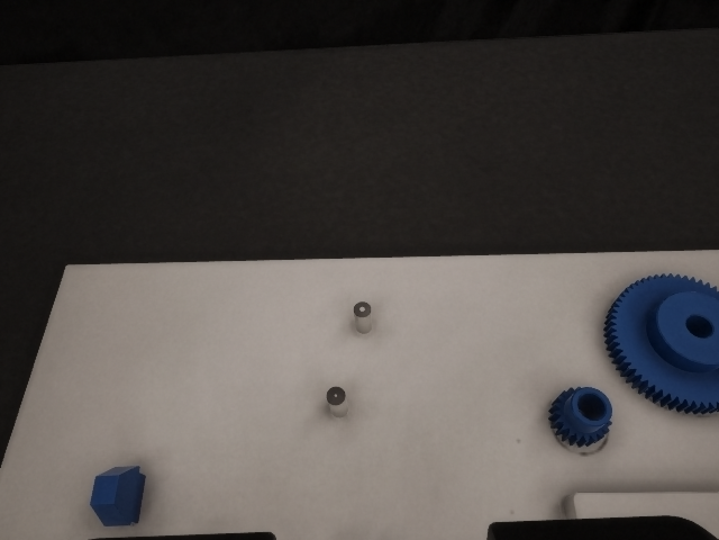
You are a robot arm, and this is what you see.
Operator: Please tell me the depth of the large blue gear at column 675, row 368 as seen from the camera. Give it in cm.
Robot: Roughly 22.3 centimeters from the viewpoint.
Operator: please estimate depth for point column 321, row 417
Give it in cm.
Robot: About 22.9 centimeters.
Operator: Need the camera-distance difference: point column 438, row 380 minus the blue block at column 119, row 511. Give it in cm.
Robot: 4.1 centimeters behind.
Operator: depth from camera for the small blue gear at column 575, row 422
Give it in cm.
Robot: 20.7 centimeters.
Operator: how far between the small blue gear at column 575, row 422 and the large blue gear at column 675, row 368
Give it in cm.
Robot: My estimate is 5.4 centimeters.
